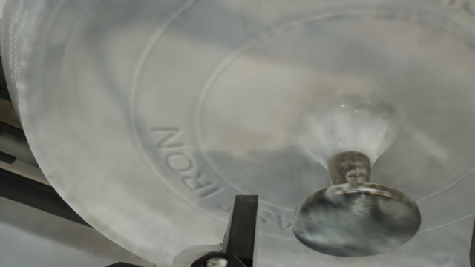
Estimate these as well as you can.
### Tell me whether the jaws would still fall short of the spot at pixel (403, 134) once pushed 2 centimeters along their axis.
yes

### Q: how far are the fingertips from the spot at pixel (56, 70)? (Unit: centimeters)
Roughly 10.3 centimeters.

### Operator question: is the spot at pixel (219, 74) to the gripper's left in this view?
yes

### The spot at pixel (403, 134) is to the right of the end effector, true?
yes

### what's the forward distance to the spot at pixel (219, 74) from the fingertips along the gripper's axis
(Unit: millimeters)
19 millimeters or so.

